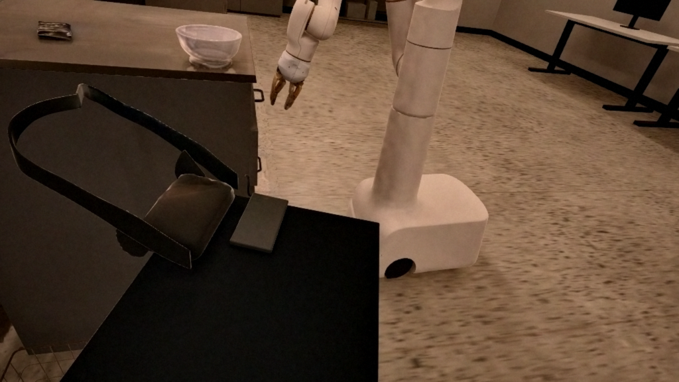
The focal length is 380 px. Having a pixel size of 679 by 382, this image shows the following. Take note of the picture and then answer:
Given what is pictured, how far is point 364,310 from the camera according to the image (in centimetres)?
56.2

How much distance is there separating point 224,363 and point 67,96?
41.9cm

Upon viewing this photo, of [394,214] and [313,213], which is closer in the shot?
[313,213]

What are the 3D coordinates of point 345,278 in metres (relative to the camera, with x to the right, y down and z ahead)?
(0.009, 0.141, 0.608)

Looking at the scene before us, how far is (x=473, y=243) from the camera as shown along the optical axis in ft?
4.94

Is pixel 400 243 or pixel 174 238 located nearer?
pixel 174 238

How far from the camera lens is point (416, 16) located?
3.643 feet

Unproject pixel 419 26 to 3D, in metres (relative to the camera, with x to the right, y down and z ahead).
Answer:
(0.234, -0.480, 1.111)

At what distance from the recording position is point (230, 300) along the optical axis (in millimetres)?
543

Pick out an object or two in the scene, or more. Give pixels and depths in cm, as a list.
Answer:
- headset (194, 223): 59.0 cm
- thin rectangular slab (263, 209): 71.3 cm
- black wrapped snack bar (43, 30): 79.6 cm
- drawer (254, 162): 90.0 cm
- white bowl (207, 50): 74.8 cm

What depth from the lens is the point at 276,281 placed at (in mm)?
584

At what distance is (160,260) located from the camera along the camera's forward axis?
58.5 cm

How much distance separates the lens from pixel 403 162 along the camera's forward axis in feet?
4.34

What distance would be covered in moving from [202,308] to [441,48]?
971 millimetres

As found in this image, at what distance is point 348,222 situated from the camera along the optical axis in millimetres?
730

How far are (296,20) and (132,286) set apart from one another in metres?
0.79

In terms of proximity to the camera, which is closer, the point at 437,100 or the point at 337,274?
the point at 337,274

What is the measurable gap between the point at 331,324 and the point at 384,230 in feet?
2.85
